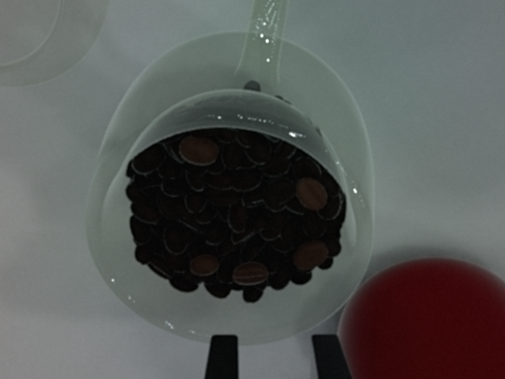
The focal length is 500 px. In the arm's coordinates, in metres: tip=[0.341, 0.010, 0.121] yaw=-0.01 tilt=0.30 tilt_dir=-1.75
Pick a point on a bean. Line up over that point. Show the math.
Bean: pixel (302, 257)
Where the gripper would land: (274, 266)
Error right in the image ≈ 0.009 m
Error up in the image ≈ 0.007 m
Image right, in the arm's axes = (cos(yaw), sin(yaw)) = (cos(-0.01), sin(-0.01)) = (1.000, -0.010)
Image up, in the arm's axes = (-sin(yaw), cos(yaw)) = (0.010, 1.000)
Move = error right × image right + error up × image up = 0.009 × (1.000, -0.010) + 0.007 × (0.010, 1.000) = (0.009, 0.007) m
Goal = tip + move = (0.341, 0.010) + (0.009, 0.007) = (0.350, 0.017) m
Length of the move = √(0.009² + 0.007²) = 0.011 m
Already lined up (within 0.02 m)? 0.011 < 0.02, so yes
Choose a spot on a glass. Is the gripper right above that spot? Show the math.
Glass: pixel (282, 89)
Where the gripper would land: (274, 266)
Error right in the image ≈ 0.001 m
Error up in the image ≈ 0.062 m
Image right, in the arm's axes = (cos(yaw), sin(yaw)) = (cos(-0.01), sin(-0.01)) = (1.000, -0.010)
Image up, in the arm's axes = (-sin(yaw), cos(yaw)) = (0.010, 1.000)
Move = error right × image right + error up × image up = 0.001 × (1.000, -0.010) + 0.062 × (0.010, 1.000) = (0.002, 0.062) m
Goal = tip + move = (0.341, 0.010) + (0.002, 0.062) = (0.343, 0.072) m
Length of the move = √(0.002² + 0.062²) = 0.062 m
Lined up (within 0.02 m)? 0.062 ≥ 0.02, so no
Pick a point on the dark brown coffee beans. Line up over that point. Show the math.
Dark brown coffee beans: pixel (232, 185)
Where the gripper would land: (274, 266)
Error right in the image ≈ -0.013 m
Error up in the image ≈ 0.030 m
Image right, in the arm's axes = (cos(yaw), sin(yaw)) = (cos(-0.01), sin(-0.01)) = (1.000, -0.010)
Image up, in the arm's axes = (-sin(yaw), cos(yaw)) = (0.010, 1.000)
Move = error right × image right + error up × image up = -0.013 × (1.000, -0.010) + 0.030 × (0.010, 1.000) = (-0.013, 0.030) m
Goal = tip + move = (0.341, 0.010) + (-0.013, 0.030) = (0.328, 0.040) m
Length of the move = √((-0.013)² + 0.030²) = 0.033 m
Already lined up (within 0.02 m)? 0.033 ≥ 0.02, so no
